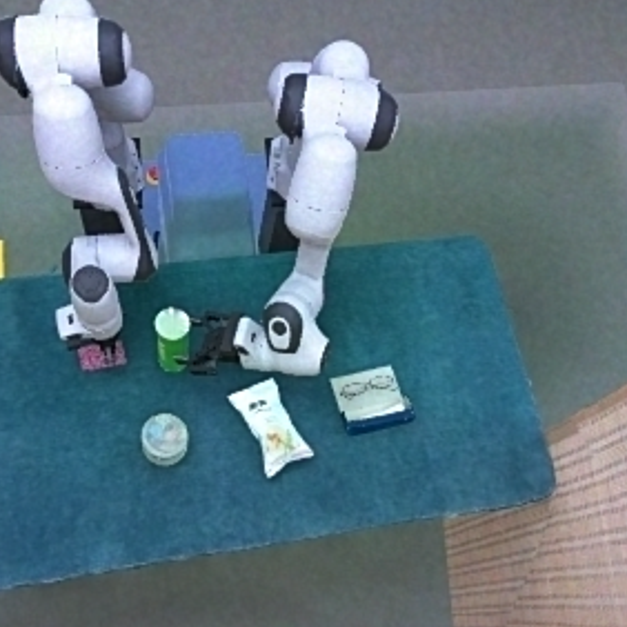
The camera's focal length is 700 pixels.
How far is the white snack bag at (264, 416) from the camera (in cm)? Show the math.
Physical size ≈ 19.8 cm
Endpoints: (249, 387), (288, 461)
Size in the image = √((288 - 249)² + (461 - 387)²) = 84 px
Distance = focal length · physical size / size in the image = 700 · 19.8 / 84 = 165.0 cm
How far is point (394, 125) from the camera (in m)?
1.211
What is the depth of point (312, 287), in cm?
143.0
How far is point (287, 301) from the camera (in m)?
1.364
